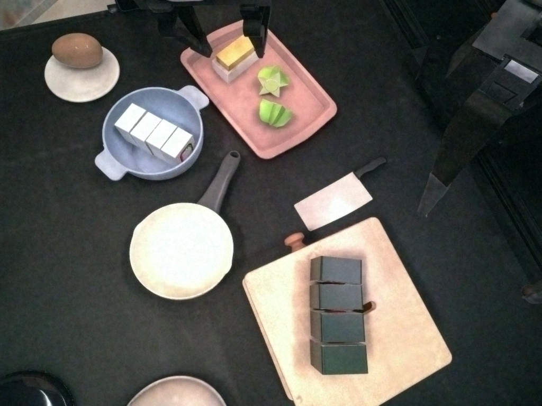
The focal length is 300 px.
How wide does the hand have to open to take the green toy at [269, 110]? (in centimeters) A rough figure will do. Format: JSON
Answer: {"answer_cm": 3}
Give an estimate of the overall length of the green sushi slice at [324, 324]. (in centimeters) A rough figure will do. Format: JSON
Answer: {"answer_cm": 5}
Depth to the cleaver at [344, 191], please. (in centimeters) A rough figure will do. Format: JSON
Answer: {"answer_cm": 42}
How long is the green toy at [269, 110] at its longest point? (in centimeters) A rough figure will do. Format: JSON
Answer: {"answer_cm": 4}
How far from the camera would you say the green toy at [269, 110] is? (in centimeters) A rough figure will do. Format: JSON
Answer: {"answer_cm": 42}
